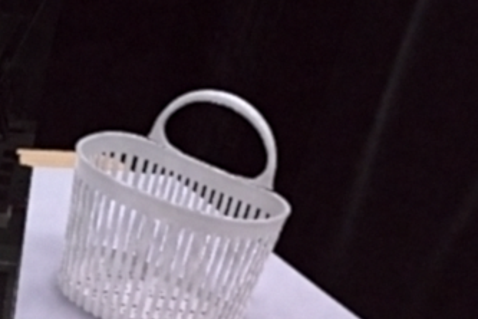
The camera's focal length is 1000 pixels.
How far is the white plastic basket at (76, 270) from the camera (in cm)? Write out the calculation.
True span ≈ 13.1 cm
Opposite edges: (70, 201), (279, 230)
Apparent span = √((279 - 70)² + (230 - 201)²) = 211 px
Depth = focal length · true span / apparent span = 1000 · 13.1 / 211 = 62.1 cm
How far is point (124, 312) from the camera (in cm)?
64.0
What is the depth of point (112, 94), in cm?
185.9
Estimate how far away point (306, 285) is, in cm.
77.1
